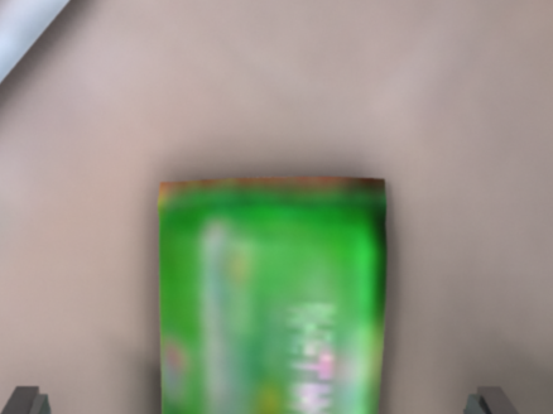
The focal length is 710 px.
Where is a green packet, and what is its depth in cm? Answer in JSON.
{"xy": [244, 264], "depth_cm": 15.7}
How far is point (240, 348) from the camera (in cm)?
16.1
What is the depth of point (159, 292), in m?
0.166
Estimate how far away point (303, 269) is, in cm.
15.6
